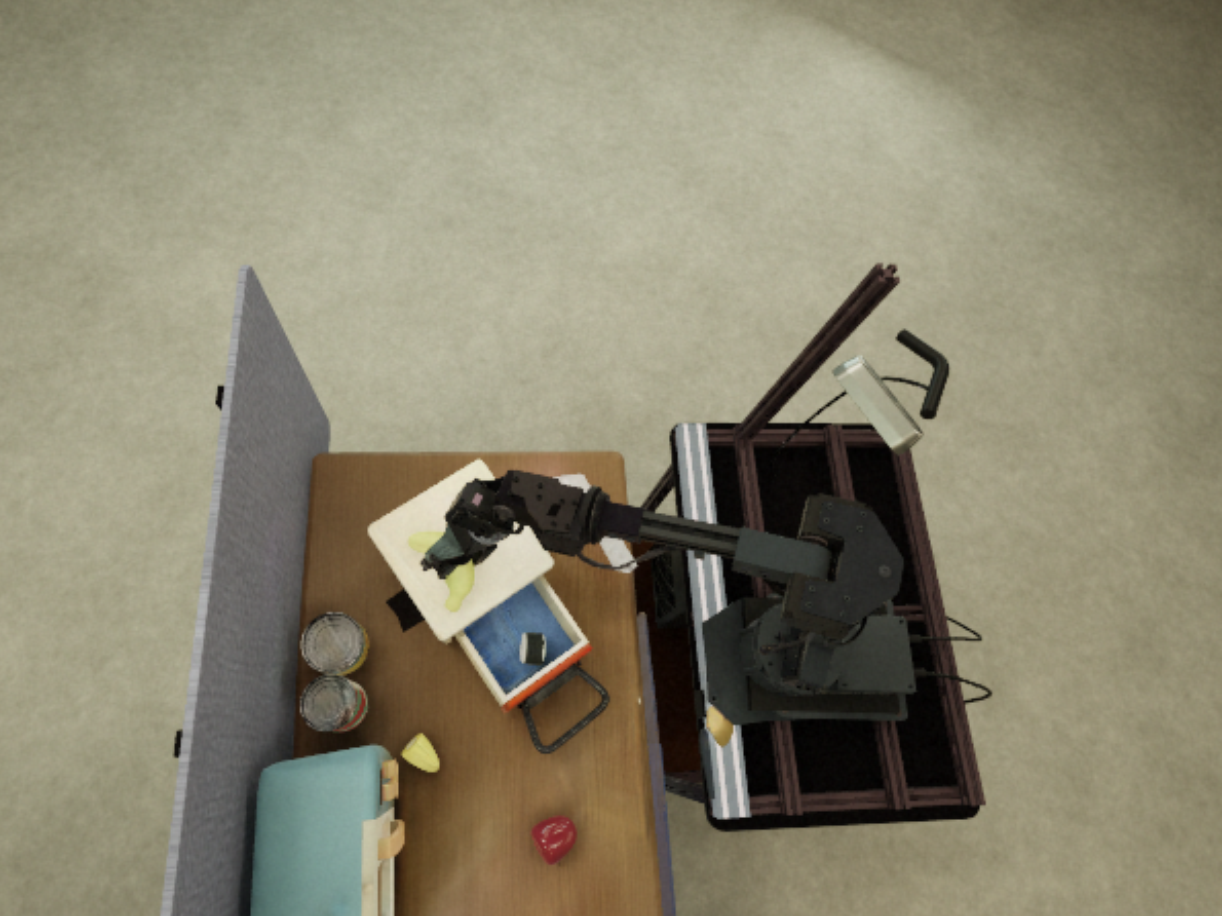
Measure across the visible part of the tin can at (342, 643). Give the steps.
Real span ≈ 7.1 cm
Edge pixels: (302, 643), (369, 643)
Span in pixels = 369 - 302 = 67 px
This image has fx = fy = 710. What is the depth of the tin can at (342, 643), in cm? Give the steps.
Depth = focal length * real span / span in pixels = 710 * 7.1 / 67 = 75.2 cm
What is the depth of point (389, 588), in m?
0.858
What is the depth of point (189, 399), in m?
1.611
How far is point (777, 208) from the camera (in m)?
1.941
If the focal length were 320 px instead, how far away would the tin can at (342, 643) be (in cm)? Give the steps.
Depth = focal length * real span / span in pixels = 320 * 7.1 / 67 = 33.9 cm
